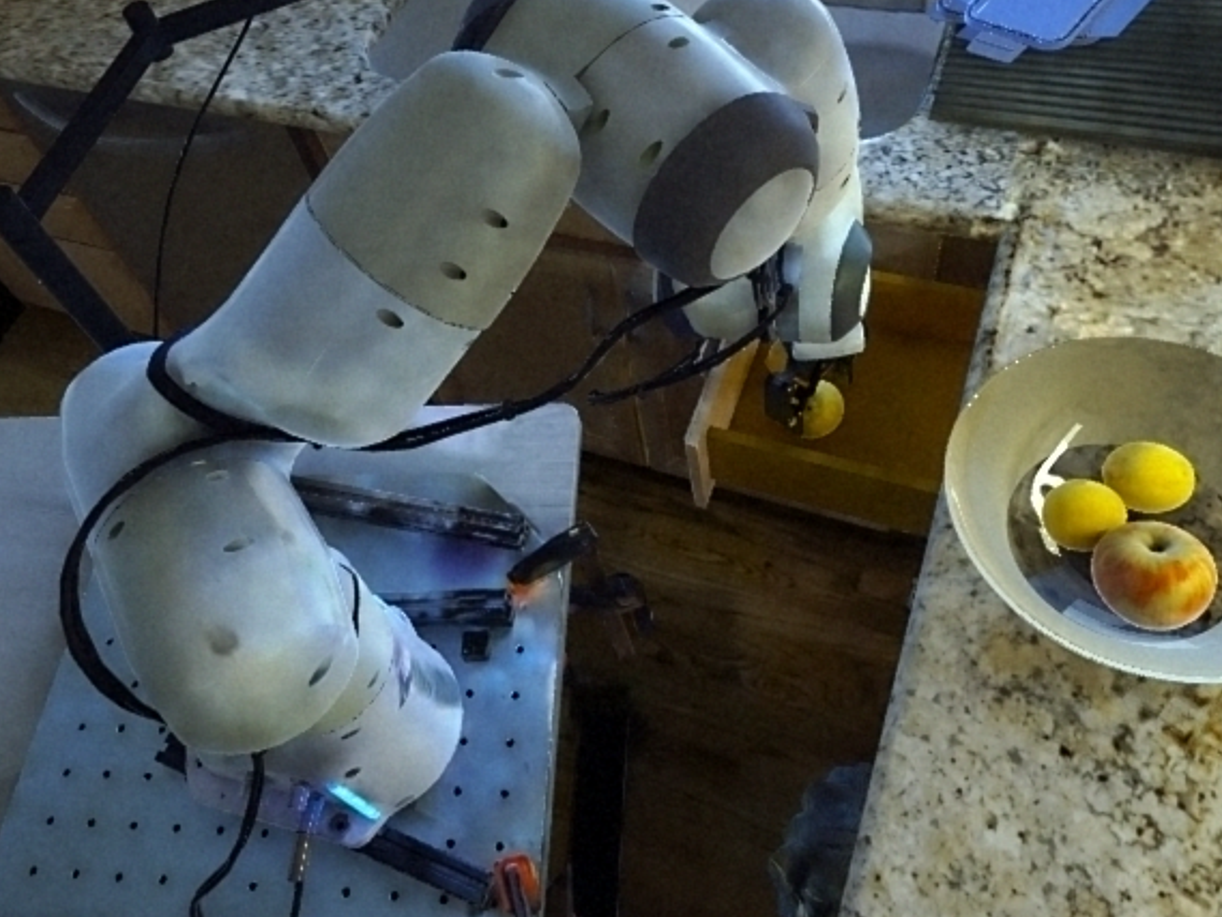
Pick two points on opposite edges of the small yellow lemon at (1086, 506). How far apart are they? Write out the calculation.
Real size ≈ 6.1 cm
Edges: (1050, 538), (1109, 487)
Apparent size = √((1109 - 1050)² + (538 - 487)²) = 78 px
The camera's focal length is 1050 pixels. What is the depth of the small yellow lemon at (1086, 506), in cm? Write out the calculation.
Depth = focal length · real size / apparent size = 1050 · 6.1 / 78 = 82.1 cm
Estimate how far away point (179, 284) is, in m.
2.05
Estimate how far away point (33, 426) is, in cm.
116.0
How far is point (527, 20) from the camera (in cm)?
52.8
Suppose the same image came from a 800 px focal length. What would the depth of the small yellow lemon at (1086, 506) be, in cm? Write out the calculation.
Depth = focal length · real size / apparent size = 800 · 6.1 / 78 = 62.6 cm
